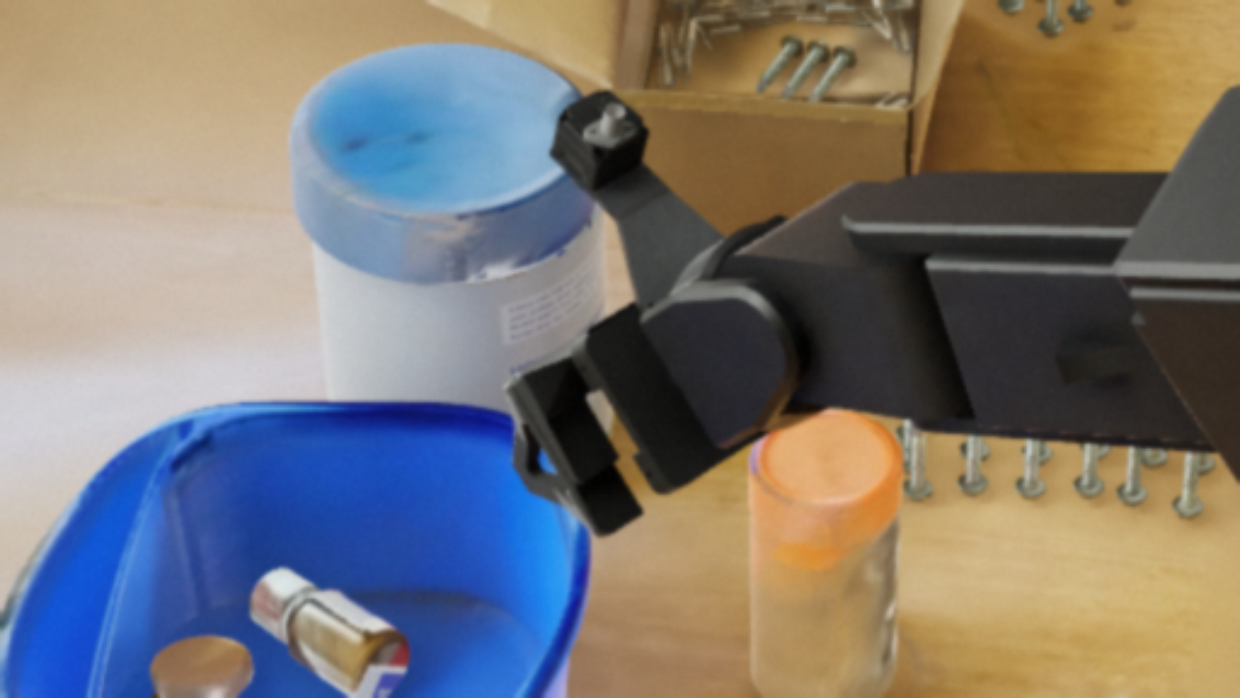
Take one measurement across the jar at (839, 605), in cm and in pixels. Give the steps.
Real span ~ 6.0 cm
Opposite edges: (750, 605), (898, 605)
Span in the image = 898 - 750 = 148 px
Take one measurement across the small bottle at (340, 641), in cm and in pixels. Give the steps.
Real span ~ 5.6 cm
Opposite edges: (288, 607), (400, 680)
Span in the image = sqrt((400 - 288)**2 + (680 - 607)**2) = 134 px
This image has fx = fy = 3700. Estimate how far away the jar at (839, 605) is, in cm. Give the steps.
Depth = focal length * real span / span in the image = 3700 * 6.0 / 148 = 150.0 cm
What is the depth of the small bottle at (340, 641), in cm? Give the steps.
Depth = focal length * real span / span in the image = 3700 * 5.6 / 134 = 154.6 cm
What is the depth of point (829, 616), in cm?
148.8
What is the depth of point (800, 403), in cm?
130.0
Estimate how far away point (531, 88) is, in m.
1.593
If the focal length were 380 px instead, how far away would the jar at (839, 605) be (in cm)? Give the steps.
Depth = focal length * real span / span in the image = 380 * 6.0 / 148 = 15.4 cm
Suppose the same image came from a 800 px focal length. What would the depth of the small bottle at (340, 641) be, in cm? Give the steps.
Depth = focal length * real span / span in the image = 800 * 5.6 / 134 = 33.4 cm
